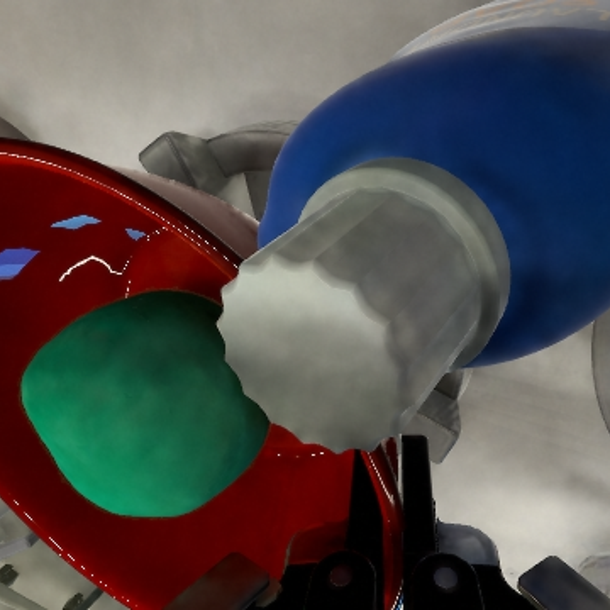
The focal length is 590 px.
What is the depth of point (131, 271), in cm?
19.1
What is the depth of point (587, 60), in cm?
6.9
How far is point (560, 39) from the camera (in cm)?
7.3
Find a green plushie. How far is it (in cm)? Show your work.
Position in the image: (153, 415)
Opposite edges: (99, 304), (187, 514)
Span in pixels = √((187 - 99)² + (514 - 304)²) = 228 px
Physical span ≈ 5.9 cm
Distance = focal length × physical span / span in pixels = 590 × 5.9 / 228 = 15.3 cm
